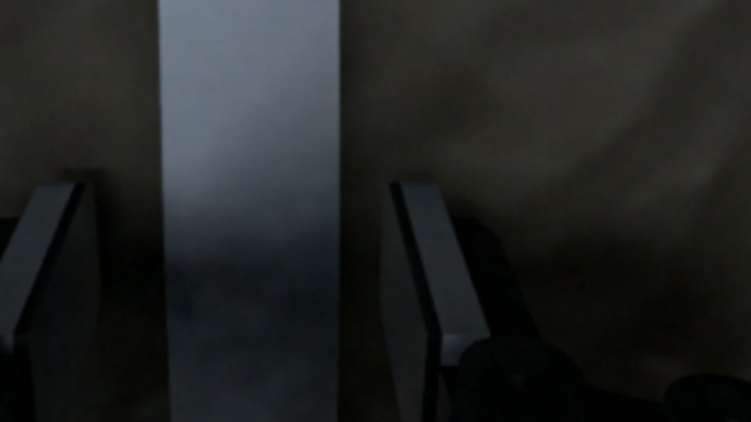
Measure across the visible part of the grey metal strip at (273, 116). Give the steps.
Physical span ≈ 2.5 cm
Endpoints: (159, 116), (338, 116)
Span in pixels = 338 − 159 = 179 px
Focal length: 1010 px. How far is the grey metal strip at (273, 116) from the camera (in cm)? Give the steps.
Distance from the camera = focal length × physical span / span in pixels = 1010 × 2.5 / 179 = 14.1 cm
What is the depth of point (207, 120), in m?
0.138
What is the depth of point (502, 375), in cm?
9.7
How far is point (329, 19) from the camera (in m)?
0.133
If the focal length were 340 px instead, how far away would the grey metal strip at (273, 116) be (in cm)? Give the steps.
Distance from the camera = focal length × physical span / span in pixels = 340 × 2.5 / 179 = 4.7 cm
